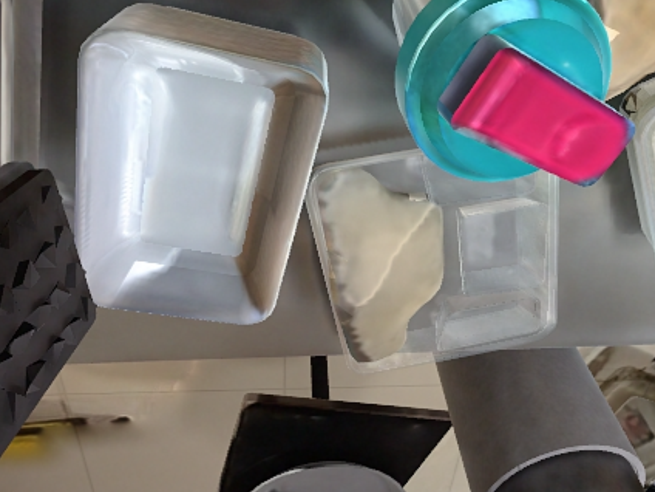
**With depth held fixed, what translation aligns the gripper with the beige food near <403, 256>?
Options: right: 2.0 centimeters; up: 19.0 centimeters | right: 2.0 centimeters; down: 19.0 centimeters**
right: 2.0 centimeters; down: 19.0 centimeters

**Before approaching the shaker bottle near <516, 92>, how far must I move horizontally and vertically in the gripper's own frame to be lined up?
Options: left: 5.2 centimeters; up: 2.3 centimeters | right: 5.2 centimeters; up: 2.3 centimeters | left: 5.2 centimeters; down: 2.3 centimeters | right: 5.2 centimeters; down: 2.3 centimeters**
right: 5.2 centimeters; down: 2.3 centimeters

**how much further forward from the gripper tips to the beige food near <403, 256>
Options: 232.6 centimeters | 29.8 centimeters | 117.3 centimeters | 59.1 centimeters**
29.8 centimeters

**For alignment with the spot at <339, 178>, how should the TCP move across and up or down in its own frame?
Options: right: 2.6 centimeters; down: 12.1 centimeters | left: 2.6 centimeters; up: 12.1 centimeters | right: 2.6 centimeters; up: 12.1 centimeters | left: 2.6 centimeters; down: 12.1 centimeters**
left: 2.6 centimeters; down: 12.1 centimeters

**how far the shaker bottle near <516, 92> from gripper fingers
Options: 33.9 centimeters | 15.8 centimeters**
15.8 centimeters

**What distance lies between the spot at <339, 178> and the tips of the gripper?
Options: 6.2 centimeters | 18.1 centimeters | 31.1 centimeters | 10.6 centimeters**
31.1 centimeters

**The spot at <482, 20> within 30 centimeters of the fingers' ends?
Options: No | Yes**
Yes

